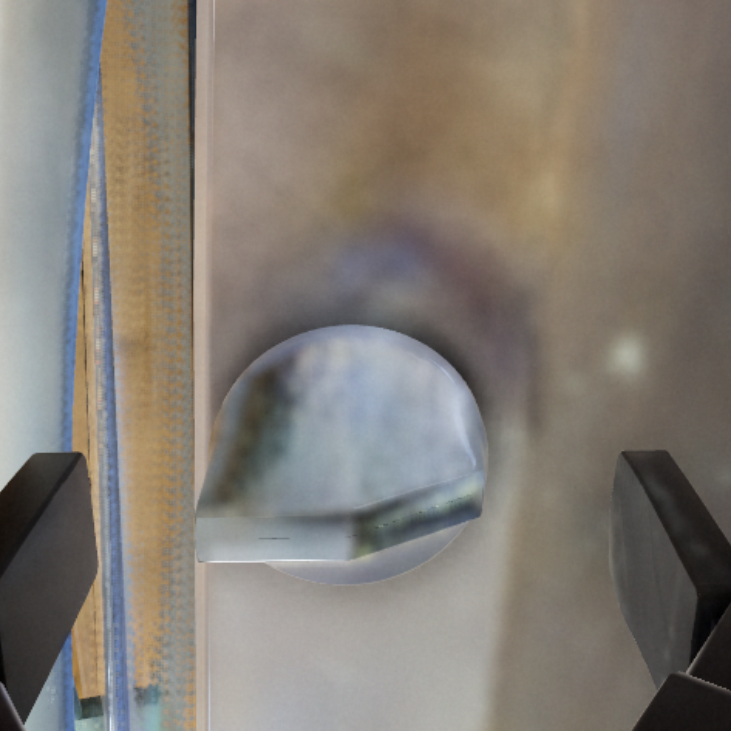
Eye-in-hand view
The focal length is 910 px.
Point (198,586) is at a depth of 19.1 centimetres.
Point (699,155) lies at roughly 14.9 centimetres from the camera.
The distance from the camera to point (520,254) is 15.0 centimetres.
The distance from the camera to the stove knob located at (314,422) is 14.1 centimetres.
